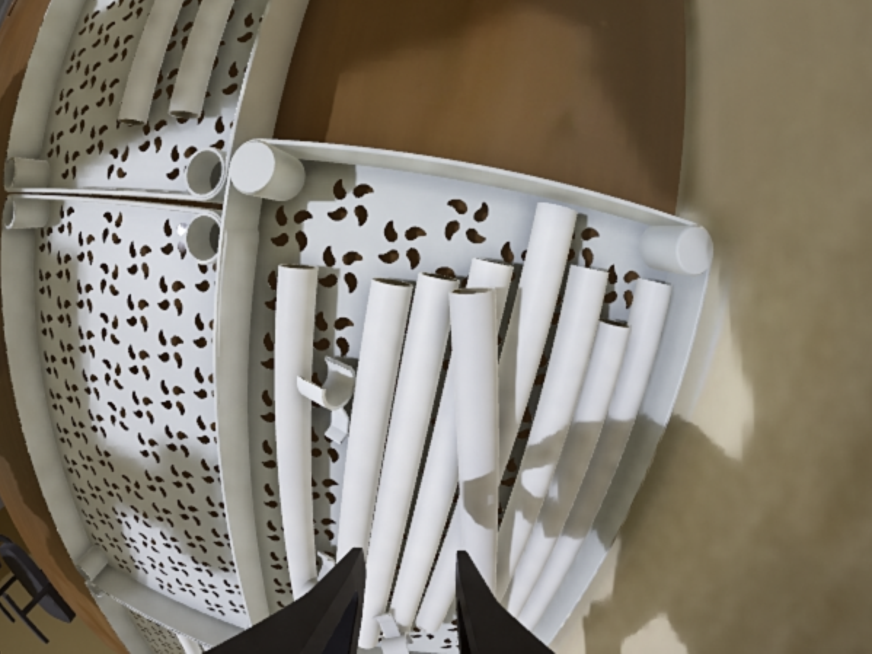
Exercise: find the lateral displacement from the fingertips to the white tray at (127, 611). Use cm. 33.7 to the left
what's the forward distance to the white rod at (470, 431) from the fingertips along the gripper's pointing direction
Use cm. Digits only. 4.2
To get my fingers lined up with the white rod at (470, 431), which way and how far do I move sideways in cm? 2.2 to the right
Tell me the sideways offset of the spot at pixel (667, 345) relative to the end effector. Use cm. 11.5 to the right
How far should the hand move laterally to line up with the spot at pixel (370, 327) in cm? 1.8 to the left
How far does the TCP still need to travel forward to reach the level of the white tray at (127, 611) in cm? Digits only. 7.5
